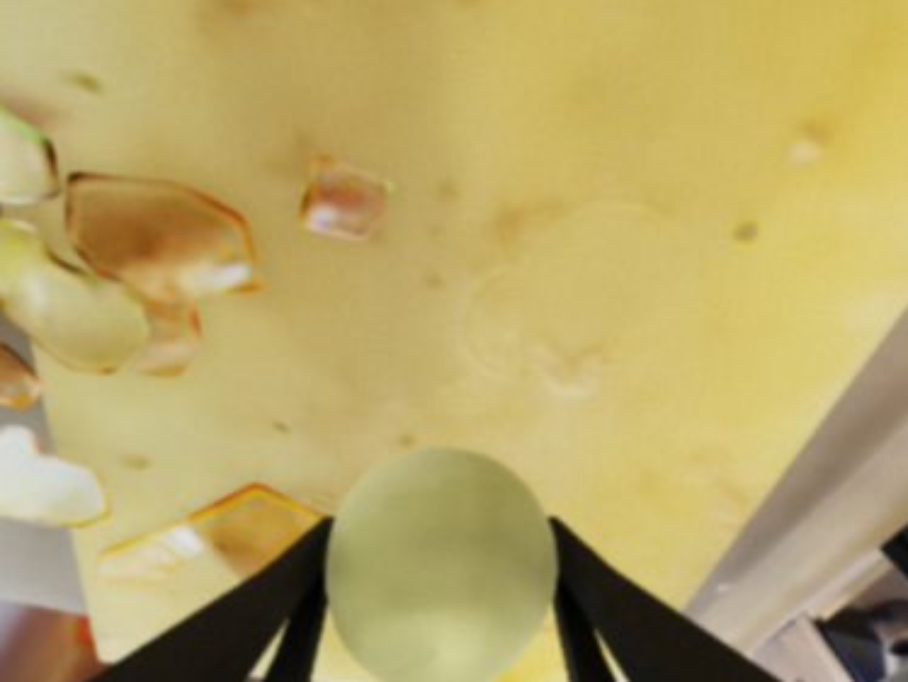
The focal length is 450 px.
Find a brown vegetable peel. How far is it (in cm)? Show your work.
Position in the image: (103, 217)
Endpoints: (111, 280), (242, 216)
Size in pixels = sqrt((242 - 111)**2 + (280 - 216)**2) = 146 px
Actual size ~ 4.5 cm
Depth = focal length * actual size / size in pixels = 450 * 4.5 / 146 = 13.9 cm
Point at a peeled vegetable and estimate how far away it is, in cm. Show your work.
Position in the image: (428, 537)
Endpoints: (325, 571), (557, 571)
Size in pixels = 557 - 325 = 232 px
Actual size ~ 5.9 cm
Depth = focal length * actual size / size in pixels = 450 * 5.9 / 232 = 11.4 cm
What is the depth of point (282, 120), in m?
0.12
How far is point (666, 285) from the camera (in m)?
0.14
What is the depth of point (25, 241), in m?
0.13
